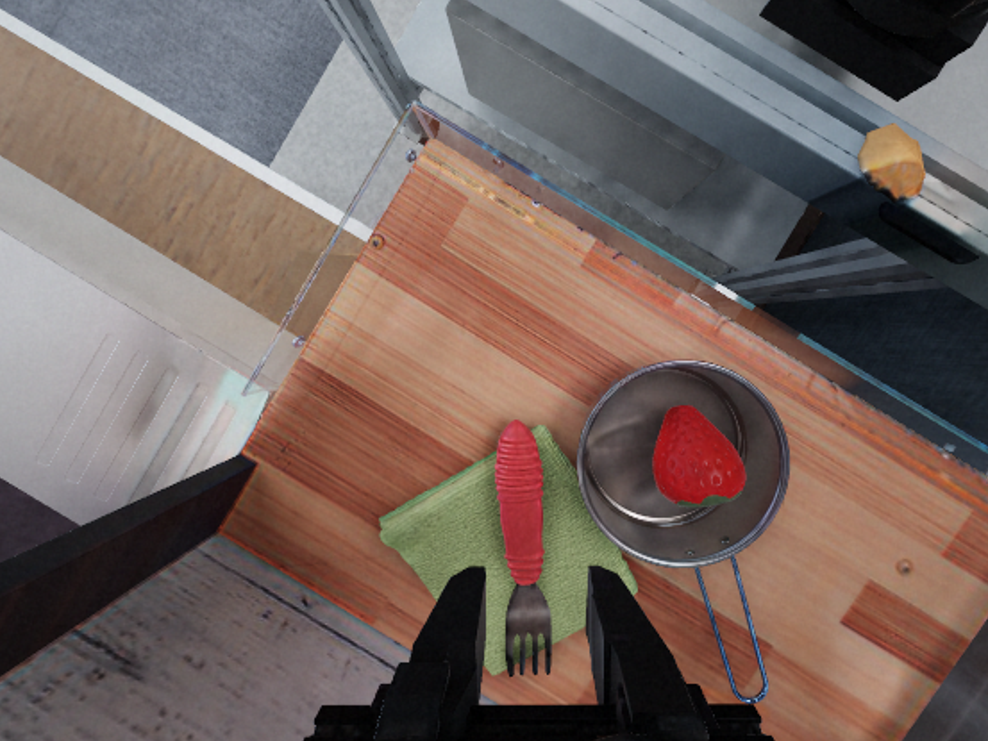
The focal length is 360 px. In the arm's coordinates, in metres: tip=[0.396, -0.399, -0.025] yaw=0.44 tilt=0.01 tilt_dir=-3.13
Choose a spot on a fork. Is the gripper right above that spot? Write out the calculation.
Fork: at (517, 511)
Going straight down, the gripper lands at: (535, 514)
Offset right in the picture ≈ -0.009 m
Offset up in the picture ≈ 0.003 m
Picture right, in the arm's axes = (cos(yaw), sin(yaw)) = (cos(0.44), sin(0.44)) = (0.905, 0.426)
Picture up, in the arm's axes = (-sin(yaw), cos(yaw)) = (-0.426, 0.905)
Move = offset right × picture right + offset up × picture up = -0.009 × (0.905, 0.426) + 0.003 × (-0.426, 0.905) = (-0.009, -0.001) m
New position = tip + move = (0.396, -0.399) + (-0.009, -0.001) = (0.387, -0.400) m
Length of the move = √((-0.009)² + (-0.001)²) = 0.009 m
Lined up (within 0.02 m)? 0.009 < 0.02, so yes
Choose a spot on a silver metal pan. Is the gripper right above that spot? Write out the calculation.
Silver metal pan: at (670, 538)
Going straight down, the gripper lands at: (535, 514)
Offset right in the picture ≈ 0.068 m
Offset up in the picture ≈ -0.017 m
Picture right, in the arm's axes = (cos(yaw), sin(yaw)) = (cos(0.44), sin(0.44)) = (0.905, 0.426)
Picture up, in the arm's axes = (-sin(yaw), cos(yaw)) = (-0.426, 0.905)
Move = offset right × picture right + offset up × picture up = 0.068 × (0.905, 0.426) + (-0.017) × (-0.426, 0.905) = (0.069, 0.014) m
New position = tip + move = (0.396, -0.399) + (0.069, 0.014) = (0.465, -0.385) m
Length of the move = √(0.069² + 0.014²) = 0.070 m
Lined up (within 0.02 m)? 0.070 ≥ 0.02, so no
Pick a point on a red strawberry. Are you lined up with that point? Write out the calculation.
Red strawberry: at (686, 468)
Going straight down, the gripper lands at: (535, 514)
Offset right in the picture ≈ 0.066 m
Offset up in the picture ≈ 0.030 m
Picture right, in the arm's axes = (cos(yaw), sin(yaw)) = (cos(0.44), sin(0.44)) = (0.905, 0.426)
Picture up, in the arm's axes = (-sin(yaw), cos(yaw)) = (-0.426, 0.905)
Move = offset right × picture right + offset up × picture up = 0.066 × (0.905, 0.426) + 0.030 × (-0.426, 0.905) = (0.047, 0.055) m
New position = tip + move = (0.396, -0.399) + (0.047, 0.055) = (0.443, -0.344) m
Length of the move = √(0.047² + 0.055²) = 0.072 m
Lined up (within 0.02 m)? 0.072 ≥ 0.02, so no
